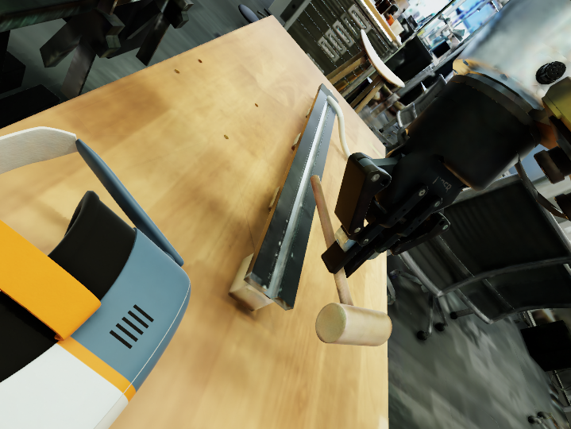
sensor-to-stool located at x=388, y=75 distance: 175.7 cm
camera depth of the wooden mallet located at x=349, y=327: 22.3 cm
depth reading for the white rope located at x=342, y=125: 77.4 cm
d(the white rope located at x=342, y=125, the stool located at x=388, y=75): 122.9 cm
Distance (the point at x=169, y=337, the wooden mallet located at x=349, y=327): 12.7 cm
how much farther the long black beam located at x=280, y=260 is than the point at x=117, y=339: 20.7 cm
estimated depth of the point at x=284, y=260: 38.6 cm
